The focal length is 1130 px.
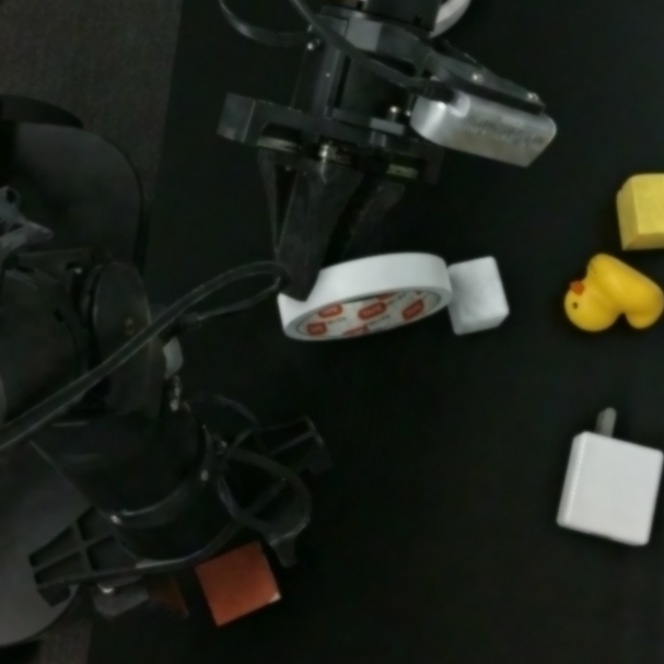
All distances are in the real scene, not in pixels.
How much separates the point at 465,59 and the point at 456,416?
0.206 metres

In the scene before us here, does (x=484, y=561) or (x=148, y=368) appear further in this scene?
(x=484, y=561)

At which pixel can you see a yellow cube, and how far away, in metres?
[648, 208], 0.632 metres

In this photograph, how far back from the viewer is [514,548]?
0.627 meters

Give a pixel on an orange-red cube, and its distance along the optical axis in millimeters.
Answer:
[240,570], 587 millimeters

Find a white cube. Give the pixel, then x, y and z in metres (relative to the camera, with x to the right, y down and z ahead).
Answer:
(479, 298), at (0.081, -0.019, 0.620)

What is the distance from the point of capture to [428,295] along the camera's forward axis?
0.620 m

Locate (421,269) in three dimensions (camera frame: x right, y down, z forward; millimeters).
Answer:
(46, -32, 571)

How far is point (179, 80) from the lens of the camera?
0.678m

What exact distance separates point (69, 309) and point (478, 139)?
0.219 m

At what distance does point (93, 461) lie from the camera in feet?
1.400

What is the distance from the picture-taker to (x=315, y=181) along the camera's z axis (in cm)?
53.7

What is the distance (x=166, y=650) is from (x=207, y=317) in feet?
0.634

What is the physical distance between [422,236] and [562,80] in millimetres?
134

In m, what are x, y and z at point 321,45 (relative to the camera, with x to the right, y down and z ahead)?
(-0.005, -0.137, 0.535)

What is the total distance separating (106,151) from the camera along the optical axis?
1229mm

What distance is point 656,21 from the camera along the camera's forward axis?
0.694 meters

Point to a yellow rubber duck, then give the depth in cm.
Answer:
(595, 313), 62.7 cm

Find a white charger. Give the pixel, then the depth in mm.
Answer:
[604,478], 612 mm

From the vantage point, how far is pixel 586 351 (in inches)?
25.60

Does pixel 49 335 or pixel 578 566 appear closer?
pixel 49 335

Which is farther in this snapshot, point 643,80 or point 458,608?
point 643,80
